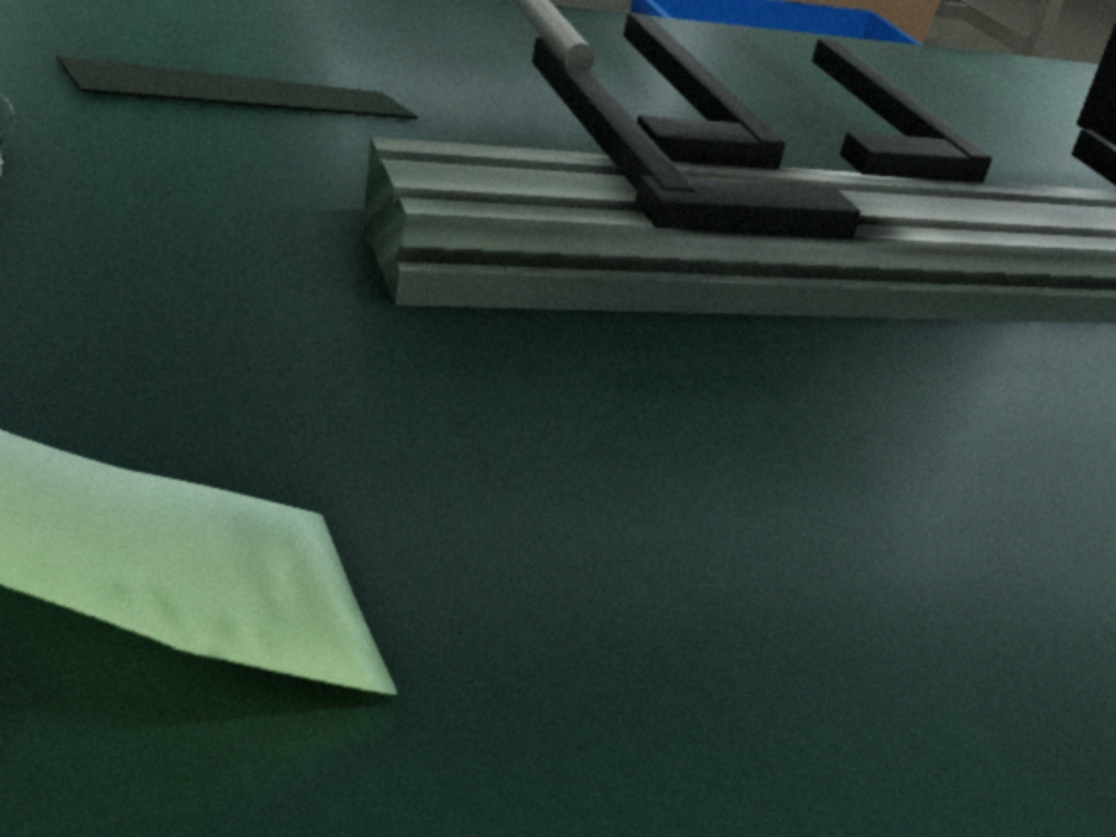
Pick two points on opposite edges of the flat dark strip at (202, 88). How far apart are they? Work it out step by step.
True span ≈ 13.1 cm
Opposite edges: (67, 73), (408, 111)
Span in the image = sqrt((408 - 67)^2 + (111 - 73)^2) = 343 px
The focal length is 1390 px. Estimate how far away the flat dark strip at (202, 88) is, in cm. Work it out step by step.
Distance = focal length * true span / span in the image = 1390 * 13.1 / 343 = 53.1 cm
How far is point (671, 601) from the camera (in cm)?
33.5
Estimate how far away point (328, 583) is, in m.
0.307
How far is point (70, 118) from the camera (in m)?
0.505
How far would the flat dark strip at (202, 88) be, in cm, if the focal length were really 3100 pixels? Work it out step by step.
Distance = focal length * true span / span in the image = 3100 * 13.1 / 343 = 118.4 cm
